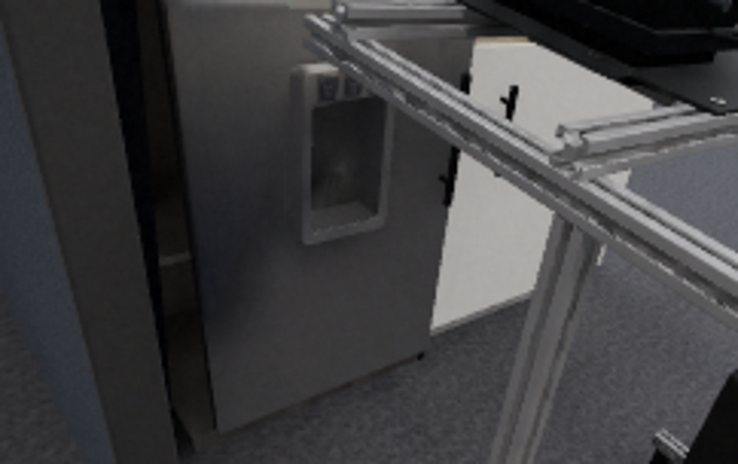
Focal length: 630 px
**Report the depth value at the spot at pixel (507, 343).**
106.7 centimetres

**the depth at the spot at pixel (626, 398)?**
95.8 centimetres

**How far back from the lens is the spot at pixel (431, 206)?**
84.8 centimetres

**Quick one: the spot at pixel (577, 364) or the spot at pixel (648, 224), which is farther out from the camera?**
the spot at pixel (577, 364)

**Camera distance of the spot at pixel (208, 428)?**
85.4 centimetres

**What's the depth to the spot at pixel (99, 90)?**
41.0 centimetres

